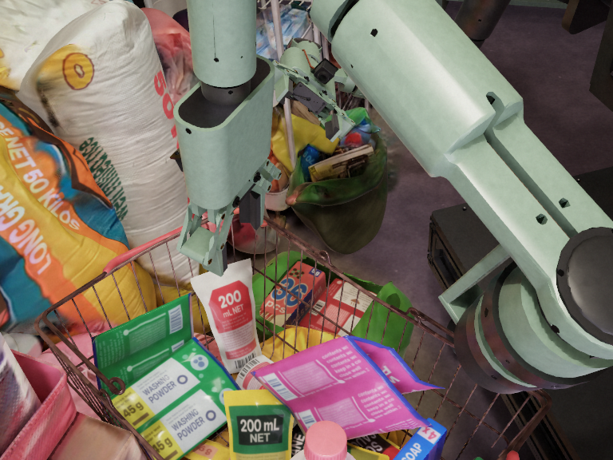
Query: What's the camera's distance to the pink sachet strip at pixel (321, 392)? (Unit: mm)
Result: 664
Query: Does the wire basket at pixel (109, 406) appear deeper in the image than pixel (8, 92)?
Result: No
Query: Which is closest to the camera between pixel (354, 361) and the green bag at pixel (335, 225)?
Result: pixel (354, 361)
